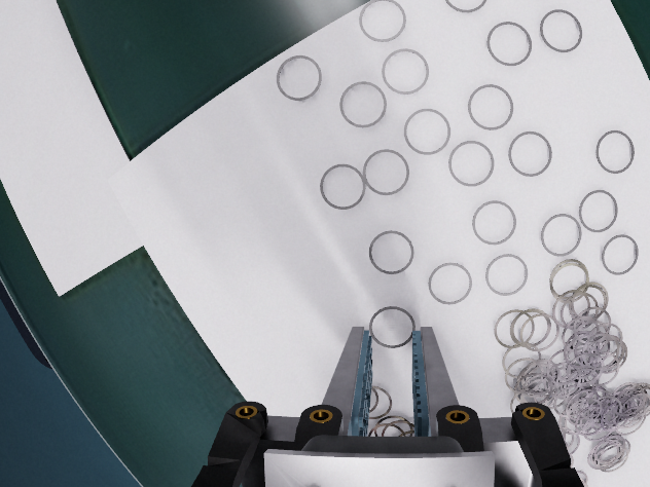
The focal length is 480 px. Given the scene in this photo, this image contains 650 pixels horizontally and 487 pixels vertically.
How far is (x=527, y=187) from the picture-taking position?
176mm

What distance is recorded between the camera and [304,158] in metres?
0.187

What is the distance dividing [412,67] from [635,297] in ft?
0.450

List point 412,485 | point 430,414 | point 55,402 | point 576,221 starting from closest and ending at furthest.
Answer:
1. point 412,485
2. point 430,414
3. point 576,221
4. point 55,402

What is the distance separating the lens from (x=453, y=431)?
10.8 cm

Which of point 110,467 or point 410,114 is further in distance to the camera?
point 110,467

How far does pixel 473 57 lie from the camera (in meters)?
0.168

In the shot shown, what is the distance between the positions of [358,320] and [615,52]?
0.507 feet

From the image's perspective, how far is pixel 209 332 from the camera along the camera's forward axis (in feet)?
0.695

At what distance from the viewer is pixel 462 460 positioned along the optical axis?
5.0 cm

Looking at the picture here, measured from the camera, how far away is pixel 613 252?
17.6 cm

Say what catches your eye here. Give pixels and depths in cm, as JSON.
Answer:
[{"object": "white paper sheet", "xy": [238, 235], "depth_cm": 19.9}]

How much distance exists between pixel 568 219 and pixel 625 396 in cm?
9.4

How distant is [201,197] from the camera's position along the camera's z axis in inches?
7.78

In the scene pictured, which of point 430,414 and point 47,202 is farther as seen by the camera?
point 47,202

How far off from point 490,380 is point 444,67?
5.28 inches

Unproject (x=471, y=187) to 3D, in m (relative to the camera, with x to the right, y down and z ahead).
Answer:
(0.056, -0.022, 0.180)

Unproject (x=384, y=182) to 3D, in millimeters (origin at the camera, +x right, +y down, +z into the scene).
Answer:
(23, -24, 185)
